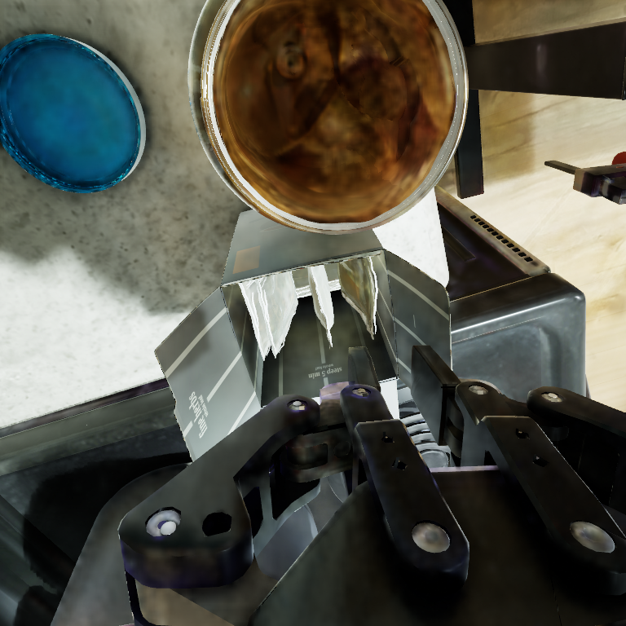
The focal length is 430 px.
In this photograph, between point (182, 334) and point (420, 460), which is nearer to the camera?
point (420, 460)

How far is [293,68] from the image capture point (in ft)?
0.707

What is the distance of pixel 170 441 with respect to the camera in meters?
0.380

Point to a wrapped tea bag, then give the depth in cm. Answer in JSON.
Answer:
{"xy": [323, 313], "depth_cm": 26.7}

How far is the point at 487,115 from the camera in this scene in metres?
1.124

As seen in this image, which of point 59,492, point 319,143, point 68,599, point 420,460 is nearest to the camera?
point 420,460

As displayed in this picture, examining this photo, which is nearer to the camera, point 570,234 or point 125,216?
point 125,216

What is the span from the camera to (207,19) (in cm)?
14.5

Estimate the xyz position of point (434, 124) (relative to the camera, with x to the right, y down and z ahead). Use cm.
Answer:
(4.5, -7.0, 15.9)

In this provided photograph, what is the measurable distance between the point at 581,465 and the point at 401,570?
0.255 ft

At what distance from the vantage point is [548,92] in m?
0.643

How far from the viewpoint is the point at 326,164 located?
233mm

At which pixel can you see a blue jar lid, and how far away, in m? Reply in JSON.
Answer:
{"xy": [84, 116], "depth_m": 0.291}

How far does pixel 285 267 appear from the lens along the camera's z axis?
0.220 m

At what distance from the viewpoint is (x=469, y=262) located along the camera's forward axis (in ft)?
1.366

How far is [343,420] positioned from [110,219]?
283mm

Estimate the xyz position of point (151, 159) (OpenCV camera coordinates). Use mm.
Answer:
(-117, -111, 308)

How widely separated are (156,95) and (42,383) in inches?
10.92

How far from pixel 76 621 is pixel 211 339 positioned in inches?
8.70
